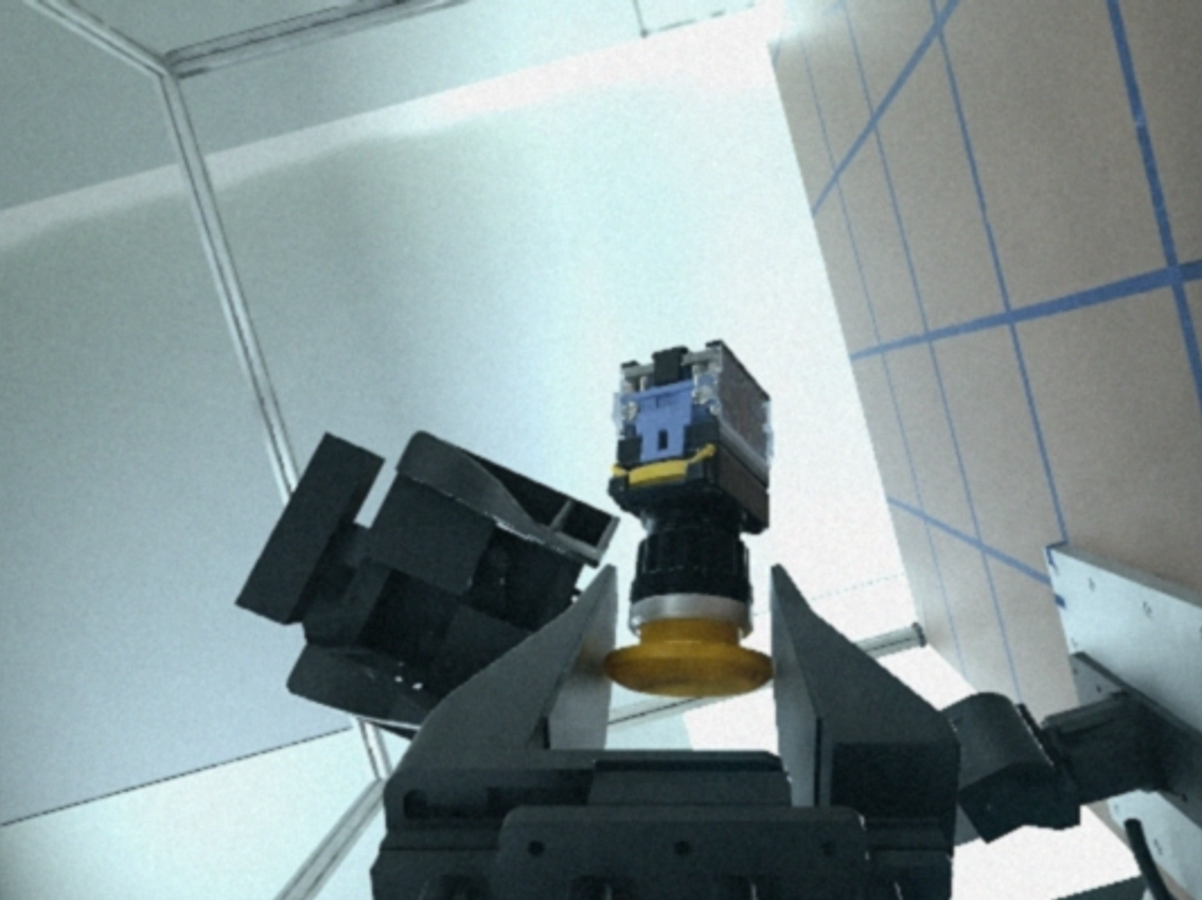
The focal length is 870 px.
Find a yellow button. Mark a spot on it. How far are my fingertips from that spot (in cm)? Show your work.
Where the fingertips would meet: pixel (698, 587), depth ≈ 21.2 cm
Yellow button: pixel (706, 413), depth ≈ 20.3 cm
Ahead = object depth − fingertip depth = 20.3 − 21.2 = -0.9 cm
Right of the fingertips ≈ 0.2 cm
Down from the fingertips ≈ -4.2 cm
Distance = √(ahead² + right² + down²) = √((-0.9)² + 0.2² + (-4.2)²) = 4.3 cm
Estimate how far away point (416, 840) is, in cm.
12.3
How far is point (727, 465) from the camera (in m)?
0.199
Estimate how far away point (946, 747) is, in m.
0.134
